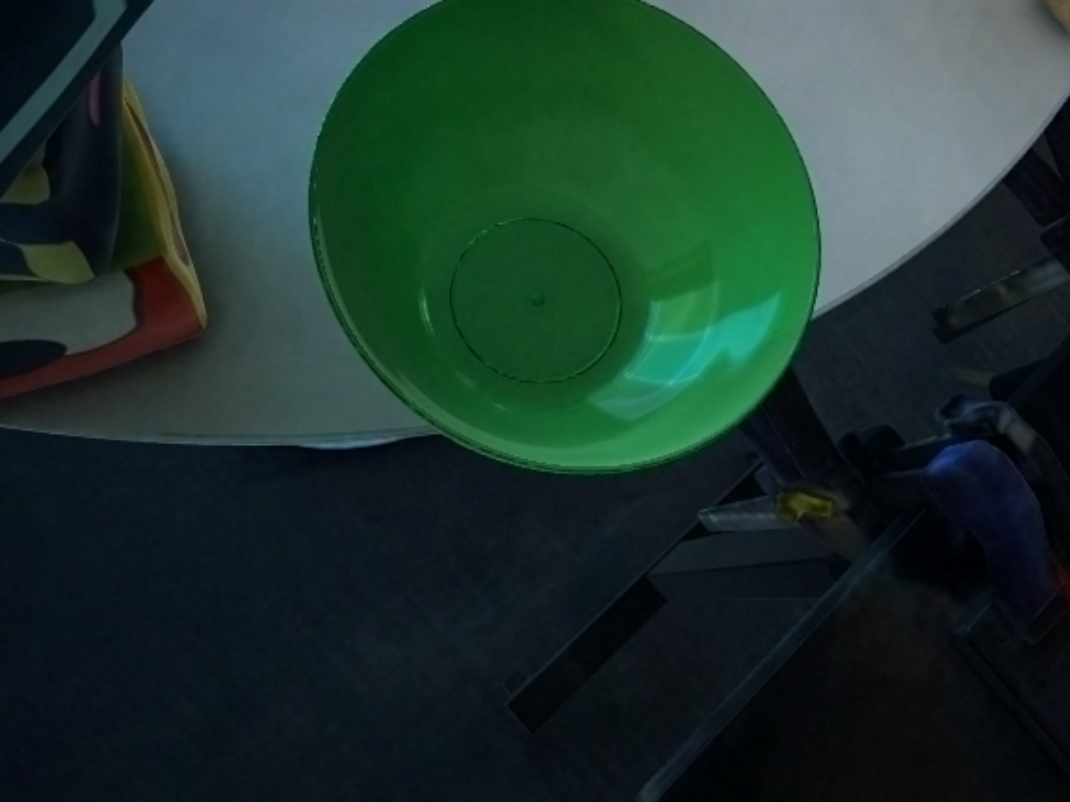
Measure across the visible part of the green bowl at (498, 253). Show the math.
Real size ≈ 15.5 cm
Edges: (310, 236), (820, 236)
Size in pixels = 820 − 310 = 510 px
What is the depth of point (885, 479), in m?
0.428
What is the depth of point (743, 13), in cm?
42.0
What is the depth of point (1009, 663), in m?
0.402
